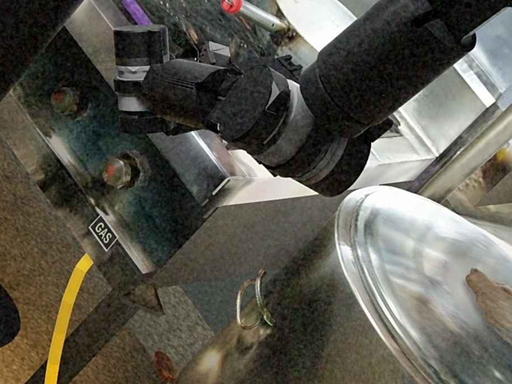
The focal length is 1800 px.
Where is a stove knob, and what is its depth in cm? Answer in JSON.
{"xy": [127, 169], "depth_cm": 263.4}
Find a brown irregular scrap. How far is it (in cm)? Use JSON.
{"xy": [505, 302], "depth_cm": 274.2}
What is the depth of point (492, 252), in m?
2.90
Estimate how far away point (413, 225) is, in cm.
277.1
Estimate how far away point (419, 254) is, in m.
2.71
